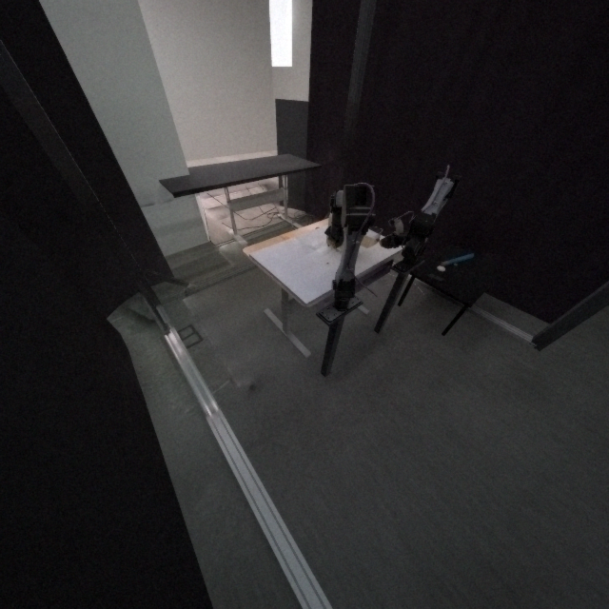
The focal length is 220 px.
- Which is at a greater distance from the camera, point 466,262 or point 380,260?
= point 466,262
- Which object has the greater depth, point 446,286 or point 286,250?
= point 446,286
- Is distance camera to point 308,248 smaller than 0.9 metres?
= no
